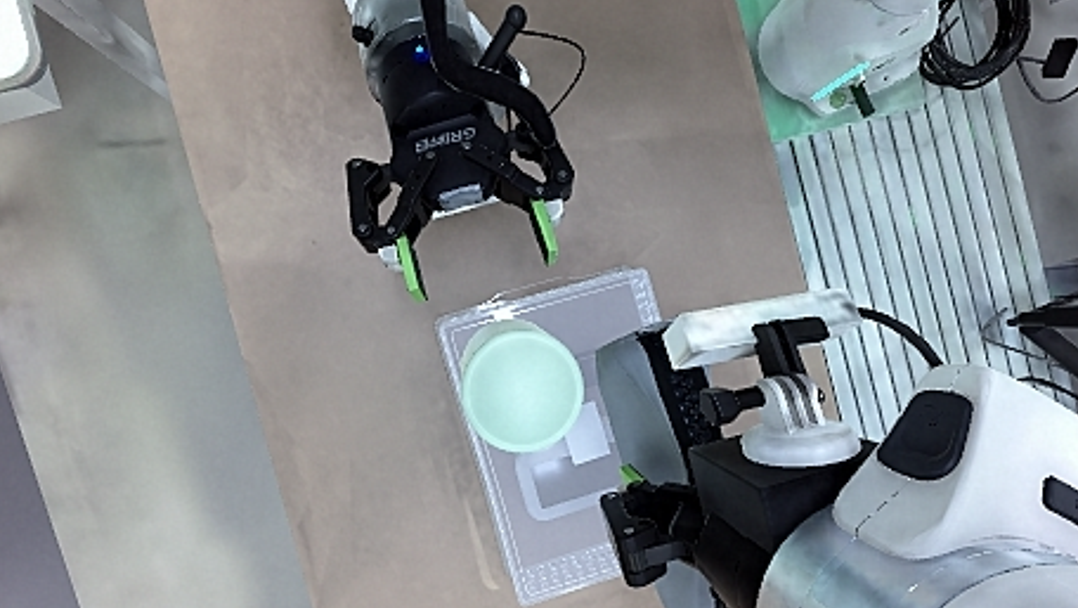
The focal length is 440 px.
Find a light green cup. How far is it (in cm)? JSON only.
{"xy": [511, 386], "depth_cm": 23.3}
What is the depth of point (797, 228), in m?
0.634
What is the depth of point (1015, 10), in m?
0.621
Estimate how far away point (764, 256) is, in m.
0.483
